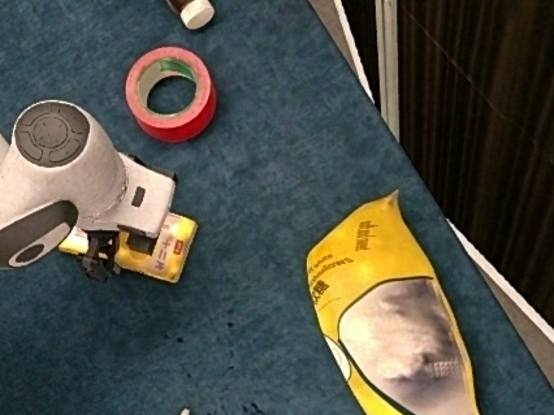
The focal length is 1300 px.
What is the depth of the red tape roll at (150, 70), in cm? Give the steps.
True size ≈ 11.0 cm
Edges: (150, 52), (192, 136)
Apparent size = √((192 − 150)² + (136 − 52)²) = 94 px
Depth = focal length × true size ÷ apparent size = 1300 × 11.0 ÷ 94 = 152.1 cm
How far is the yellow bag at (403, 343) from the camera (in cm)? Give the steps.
True size ≈ 13.9 cm
Edges: (342, 371), (455, 320)
Apparent size = √((455 − 342)² + (371 − 320)²) = 124 px
Depth = focal length × true size ÷ apparent size = 1300 × 13.9 ÷ 124 = 145.7 cm
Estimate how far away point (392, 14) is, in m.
1.668
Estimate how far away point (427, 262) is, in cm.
147.6
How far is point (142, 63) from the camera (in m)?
1.553
